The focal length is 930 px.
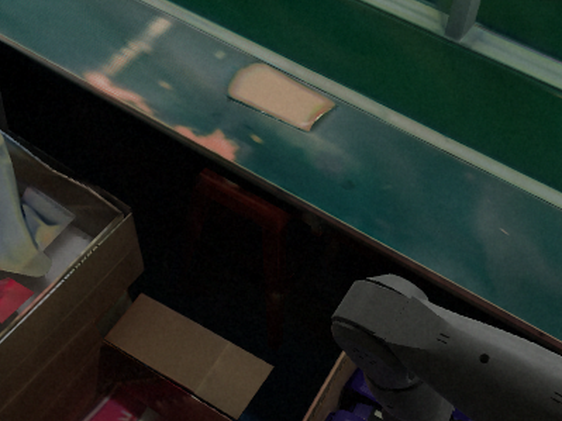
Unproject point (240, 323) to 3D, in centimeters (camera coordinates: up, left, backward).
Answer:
(-31.1, 11.3, -257.3)

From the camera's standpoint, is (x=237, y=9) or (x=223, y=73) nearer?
(x=223, y=73)

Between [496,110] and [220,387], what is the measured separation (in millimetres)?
889

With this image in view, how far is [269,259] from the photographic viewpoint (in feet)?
7.58

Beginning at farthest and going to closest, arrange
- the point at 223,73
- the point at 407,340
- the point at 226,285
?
the point at 226,285 > the point at 223,73 > the point at 407,340

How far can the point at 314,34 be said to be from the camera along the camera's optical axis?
7.329 ft

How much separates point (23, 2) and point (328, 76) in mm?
767

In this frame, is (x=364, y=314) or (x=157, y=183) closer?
(x=364, y=314)

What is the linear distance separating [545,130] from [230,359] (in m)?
0.89

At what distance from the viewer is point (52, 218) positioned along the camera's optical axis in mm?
2275

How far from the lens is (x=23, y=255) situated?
218.7 cm

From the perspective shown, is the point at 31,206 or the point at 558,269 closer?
the point at 558,269

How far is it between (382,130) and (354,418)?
24.52 inches

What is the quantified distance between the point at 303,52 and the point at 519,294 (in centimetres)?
78.5

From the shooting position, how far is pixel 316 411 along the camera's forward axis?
1660mm

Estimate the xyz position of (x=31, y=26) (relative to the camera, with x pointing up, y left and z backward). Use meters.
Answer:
(0.436, 0.589, -2.183)

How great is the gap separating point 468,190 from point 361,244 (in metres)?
0.25

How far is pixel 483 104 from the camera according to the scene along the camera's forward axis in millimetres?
2105

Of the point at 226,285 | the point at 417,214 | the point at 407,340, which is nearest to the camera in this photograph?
the point at 407,340

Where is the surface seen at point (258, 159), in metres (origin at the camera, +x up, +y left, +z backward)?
(0.106, 0.047, -1.942)

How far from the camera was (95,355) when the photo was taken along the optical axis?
7.365 ft

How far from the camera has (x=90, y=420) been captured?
2269 millimetres

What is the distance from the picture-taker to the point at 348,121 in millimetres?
2032
